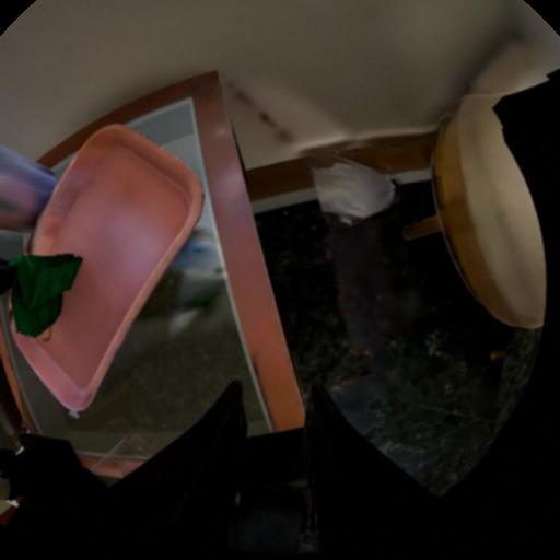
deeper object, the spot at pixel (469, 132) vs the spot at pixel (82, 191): spot at pixel (469, 132)
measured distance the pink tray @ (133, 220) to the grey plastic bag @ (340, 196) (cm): 52
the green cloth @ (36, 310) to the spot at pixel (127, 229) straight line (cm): 17
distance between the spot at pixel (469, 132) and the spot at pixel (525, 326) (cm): 43
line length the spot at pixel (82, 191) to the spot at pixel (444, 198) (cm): 61
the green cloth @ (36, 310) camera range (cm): 22
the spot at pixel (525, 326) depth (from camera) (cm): 38
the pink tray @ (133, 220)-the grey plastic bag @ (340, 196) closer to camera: pink tray
